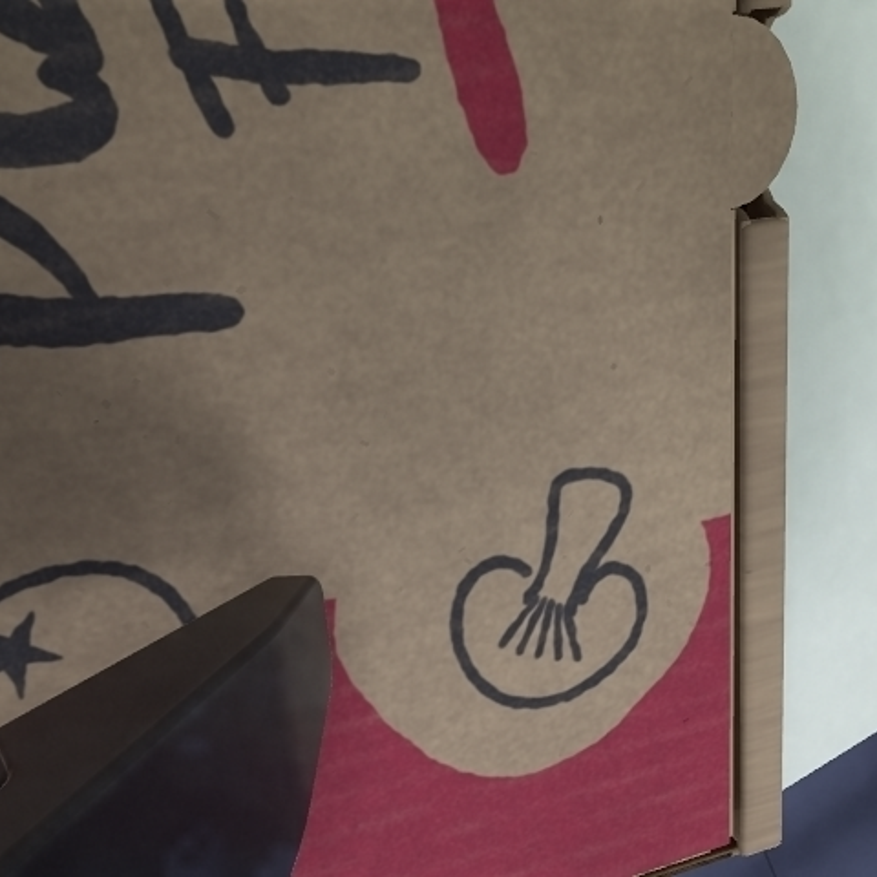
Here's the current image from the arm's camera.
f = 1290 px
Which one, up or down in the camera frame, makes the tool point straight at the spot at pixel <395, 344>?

Up

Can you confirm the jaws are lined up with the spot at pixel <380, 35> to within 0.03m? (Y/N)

N

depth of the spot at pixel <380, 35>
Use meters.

Approx. 0.11m

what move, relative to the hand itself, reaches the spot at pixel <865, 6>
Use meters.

Right: 0.02m, then up: 0.05m, then forward: 0.09m

